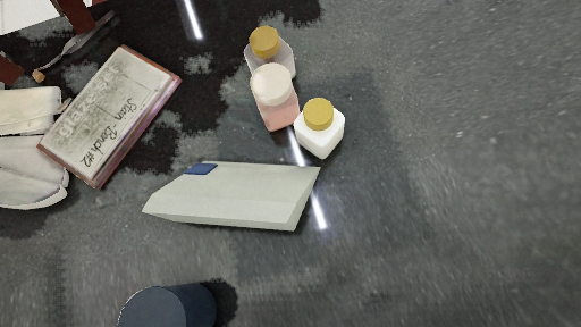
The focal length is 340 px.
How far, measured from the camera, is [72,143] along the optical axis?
1.226 ft

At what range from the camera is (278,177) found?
32.3cm

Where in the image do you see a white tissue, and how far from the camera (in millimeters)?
[45, 191], 354 millimeters

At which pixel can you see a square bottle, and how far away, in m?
[318, 141], 0.306 m

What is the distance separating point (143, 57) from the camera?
1.324 feet

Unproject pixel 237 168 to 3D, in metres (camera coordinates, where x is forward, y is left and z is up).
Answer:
(0.344, 0.054, -0.005)

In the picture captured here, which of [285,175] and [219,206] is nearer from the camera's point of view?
[219,206]

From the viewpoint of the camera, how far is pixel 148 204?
290mm

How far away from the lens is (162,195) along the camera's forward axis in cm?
29.1

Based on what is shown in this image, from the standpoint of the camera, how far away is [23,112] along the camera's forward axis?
1.302ft

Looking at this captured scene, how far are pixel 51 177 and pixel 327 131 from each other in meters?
0.303

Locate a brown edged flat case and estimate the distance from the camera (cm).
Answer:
(103,118), 37.8 cm

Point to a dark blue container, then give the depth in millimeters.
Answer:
[205, 308], 293 millimeters

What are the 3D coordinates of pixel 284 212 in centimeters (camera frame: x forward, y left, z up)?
(27.5, 0.5, -4.0)

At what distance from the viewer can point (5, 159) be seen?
0.385 m

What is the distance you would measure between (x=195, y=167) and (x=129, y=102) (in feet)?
0.386

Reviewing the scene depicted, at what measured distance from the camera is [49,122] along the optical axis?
1.302 feet

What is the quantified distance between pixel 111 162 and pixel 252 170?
15.9cm

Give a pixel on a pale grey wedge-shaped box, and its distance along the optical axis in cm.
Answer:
(221,184), 30.9 cm

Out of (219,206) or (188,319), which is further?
(219,206)

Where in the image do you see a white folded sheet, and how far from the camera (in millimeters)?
(32, 160), 383 millimeters

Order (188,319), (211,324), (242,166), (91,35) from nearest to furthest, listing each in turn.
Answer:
(188,319), (211,324), (242,166), (91,35)

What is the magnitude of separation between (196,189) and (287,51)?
159 mm
